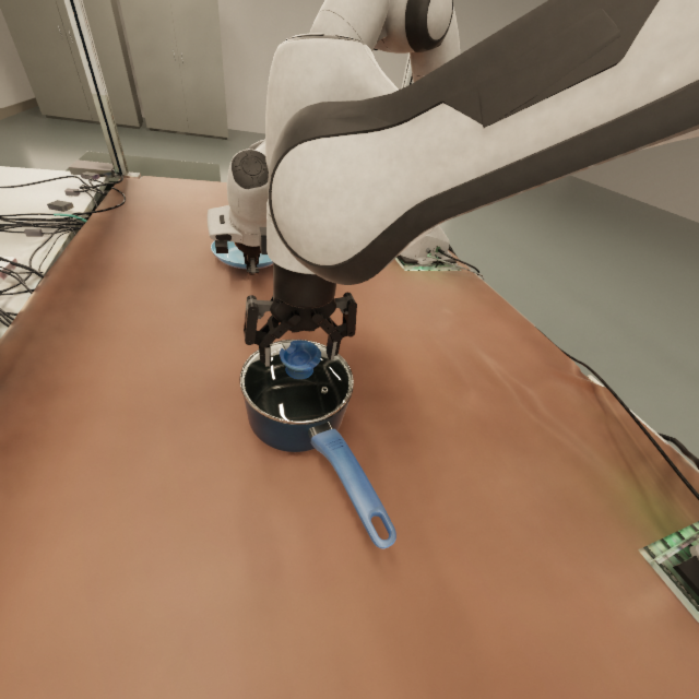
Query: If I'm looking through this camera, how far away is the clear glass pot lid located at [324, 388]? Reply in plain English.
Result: 463 mm or so.
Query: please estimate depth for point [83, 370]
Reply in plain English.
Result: Estimated at 539 mm.
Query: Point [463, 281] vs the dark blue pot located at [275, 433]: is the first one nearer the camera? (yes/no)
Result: No.
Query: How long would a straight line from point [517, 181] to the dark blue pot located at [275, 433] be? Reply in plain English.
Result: Around 405 mm, point to point.
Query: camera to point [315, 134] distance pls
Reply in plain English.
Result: 159 mm or so.
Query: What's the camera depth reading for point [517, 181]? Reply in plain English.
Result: Depth: 138 mm.
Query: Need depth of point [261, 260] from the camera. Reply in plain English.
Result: 913 mm.
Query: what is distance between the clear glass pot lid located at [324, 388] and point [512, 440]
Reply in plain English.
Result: About 372 mm, straight-line.
